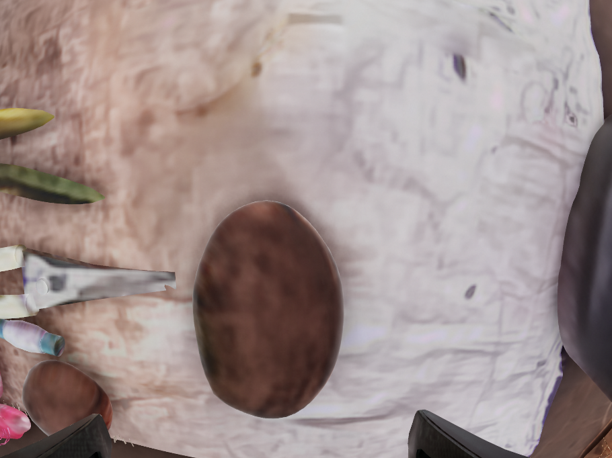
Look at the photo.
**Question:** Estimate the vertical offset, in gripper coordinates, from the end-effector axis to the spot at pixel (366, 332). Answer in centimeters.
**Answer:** down by 1.5

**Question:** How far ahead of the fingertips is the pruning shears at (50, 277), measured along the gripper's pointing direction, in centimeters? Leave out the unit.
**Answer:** 9.4

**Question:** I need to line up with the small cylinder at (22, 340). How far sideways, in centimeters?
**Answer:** left by 14.9

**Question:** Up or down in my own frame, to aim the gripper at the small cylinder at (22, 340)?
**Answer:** down

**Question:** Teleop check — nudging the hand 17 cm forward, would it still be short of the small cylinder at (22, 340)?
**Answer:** no

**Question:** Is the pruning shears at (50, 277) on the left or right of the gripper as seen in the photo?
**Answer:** left

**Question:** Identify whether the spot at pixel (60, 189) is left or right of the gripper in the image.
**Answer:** left

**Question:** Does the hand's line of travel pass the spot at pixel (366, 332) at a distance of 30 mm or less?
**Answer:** no

